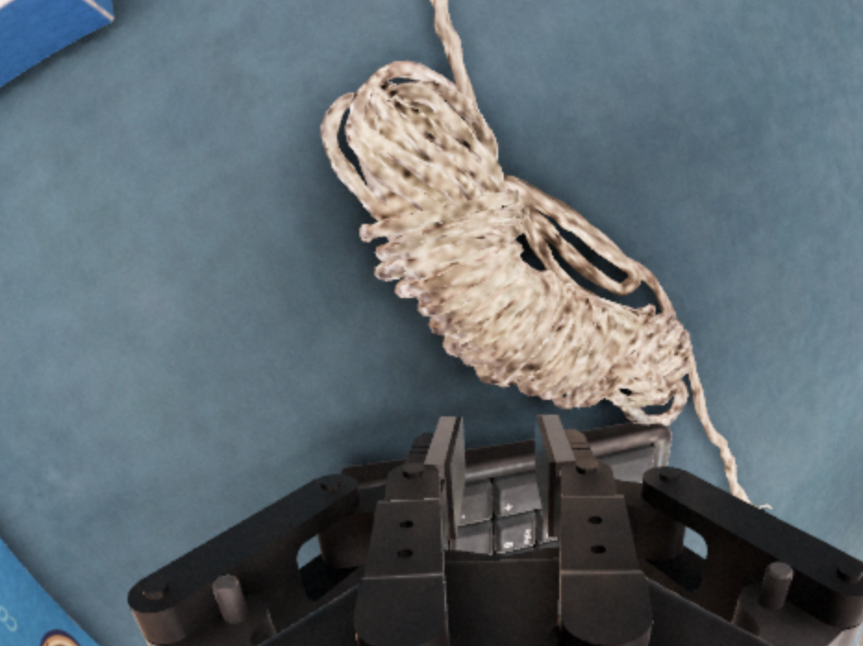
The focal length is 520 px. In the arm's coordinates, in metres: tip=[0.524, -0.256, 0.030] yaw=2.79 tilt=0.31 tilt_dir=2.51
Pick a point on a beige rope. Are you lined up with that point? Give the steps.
Beige rope: pixel (536, 228)
Where the gripper would land: (461, 395)
Offset right in the picture ≈ 0.029 m
Offset up in the picture ≈ 0.063 m
Picture right, in the arm's axes = (cos(yaw), sin(yaw)) = (cos(2.79), sin(2.79)) = (-0.939, 0.344)
Picture up, in the arm's axes = (-sin(yaw), cos(yaw)) = (-0.344, -0.939)
Move = offset right · picture right + offset up · picture up = 0.029 · (-0.939, 0.344) + 0.063 · (-0.344, -0.939) = (-0.049, -0.049) m
Goal = tip + move = (0.524, -0.256) + (-0.049, -0.049) = (0.475, -0.305) m
Length of the move = √((-0.049)² + (-0.049)²) = 0.069 m
Lined up (within 0.02 m)? 0.069 ≥ 0.02, so no
